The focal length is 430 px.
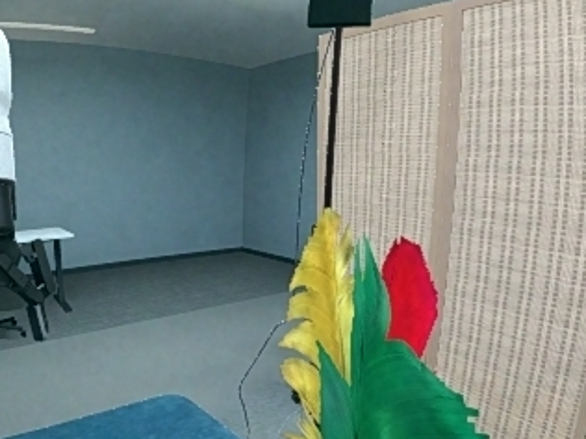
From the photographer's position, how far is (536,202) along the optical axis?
81.7 centimetres

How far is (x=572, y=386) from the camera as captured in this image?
0.726 metres

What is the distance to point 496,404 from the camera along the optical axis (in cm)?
89.4

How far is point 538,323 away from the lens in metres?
0.808

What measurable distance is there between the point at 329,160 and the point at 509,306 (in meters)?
0.540

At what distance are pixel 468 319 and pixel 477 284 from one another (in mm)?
95

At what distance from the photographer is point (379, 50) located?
1.204 meters

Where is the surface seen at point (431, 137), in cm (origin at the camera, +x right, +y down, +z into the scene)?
(35.1, -21.8, 107.3)

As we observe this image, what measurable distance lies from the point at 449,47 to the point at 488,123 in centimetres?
24.3

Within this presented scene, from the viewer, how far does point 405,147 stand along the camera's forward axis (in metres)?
1.147

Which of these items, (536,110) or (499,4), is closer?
(536,110)

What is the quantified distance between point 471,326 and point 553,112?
545 millimetres

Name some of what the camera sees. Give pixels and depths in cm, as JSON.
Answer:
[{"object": "tripod stand", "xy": [351, 13], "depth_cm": 97.1}]

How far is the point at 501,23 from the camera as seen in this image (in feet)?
2.835

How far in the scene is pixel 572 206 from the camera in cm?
74.4

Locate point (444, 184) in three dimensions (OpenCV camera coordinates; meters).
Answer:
(0.376, -0.094, 1.042)

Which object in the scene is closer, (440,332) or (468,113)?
(468,113)

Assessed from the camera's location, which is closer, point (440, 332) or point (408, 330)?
point (408, 330)
